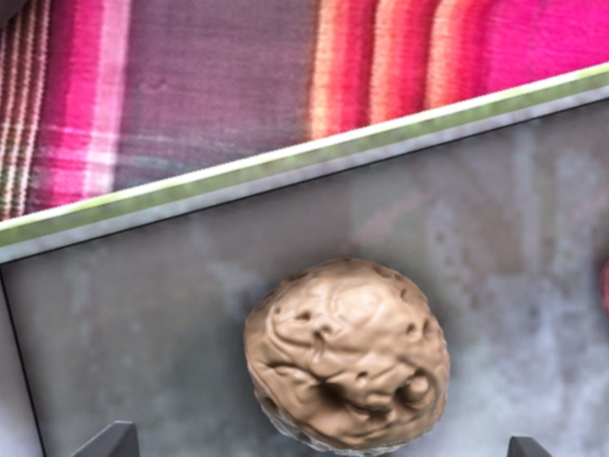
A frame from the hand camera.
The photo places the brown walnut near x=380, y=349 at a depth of 4.3 inches.
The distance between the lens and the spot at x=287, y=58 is 5.7 inches.
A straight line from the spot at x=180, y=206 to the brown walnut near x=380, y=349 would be 1.7 inches long.
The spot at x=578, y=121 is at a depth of 5.4 inches.
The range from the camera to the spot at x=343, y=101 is 5.6 inches.
